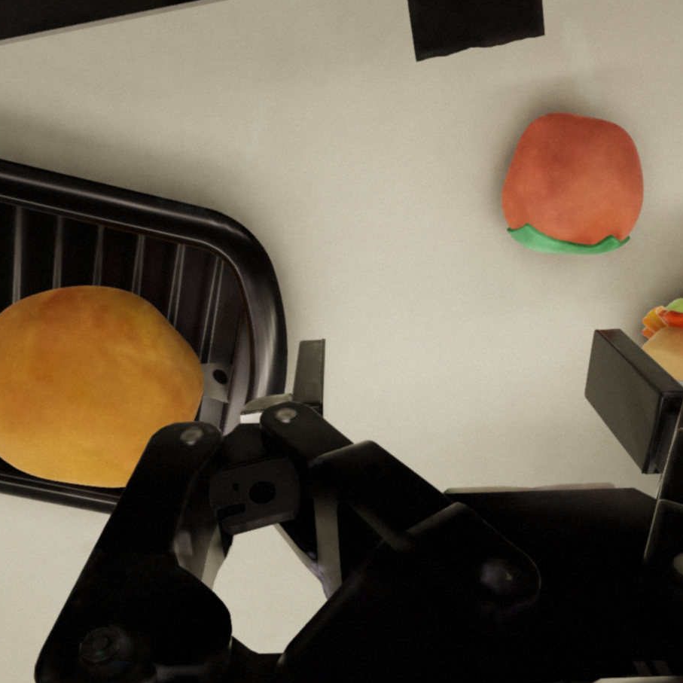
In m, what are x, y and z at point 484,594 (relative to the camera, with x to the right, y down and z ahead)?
(0.018, 0.031, 0.074)

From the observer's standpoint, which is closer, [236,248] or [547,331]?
[236,248]

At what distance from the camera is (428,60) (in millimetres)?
236

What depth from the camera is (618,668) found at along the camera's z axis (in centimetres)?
7.1

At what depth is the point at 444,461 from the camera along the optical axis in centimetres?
30.5

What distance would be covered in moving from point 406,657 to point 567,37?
0.777ft

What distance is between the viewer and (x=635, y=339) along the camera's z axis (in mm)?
279

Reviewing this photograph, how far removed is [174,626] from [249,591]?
0.939ft

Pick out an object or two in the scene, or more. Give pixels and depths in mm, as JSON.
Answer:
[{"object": "orange round toy", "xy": [93, 361], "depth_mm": 203}, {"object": "red toy fruit", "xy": [591, 193], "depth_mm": 209}]

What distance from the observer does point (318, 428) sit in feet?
0.385

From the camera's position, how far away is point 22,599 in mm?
344

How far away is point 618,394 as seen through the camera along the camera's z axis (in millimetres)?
150

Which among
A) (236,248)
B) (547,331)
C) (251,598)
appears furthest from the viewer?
(251,598)

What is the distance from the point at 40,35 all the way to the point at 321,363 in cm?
18.8

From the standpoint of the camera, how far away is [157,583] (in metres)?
0.082

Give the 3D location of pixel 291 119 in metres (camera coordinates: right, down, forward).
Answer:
(-0.021, -0.090, 0.245)

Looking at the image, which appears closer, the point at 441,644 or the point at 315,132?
the point at 441,644

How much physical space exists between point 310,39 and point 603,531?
0.691 feet
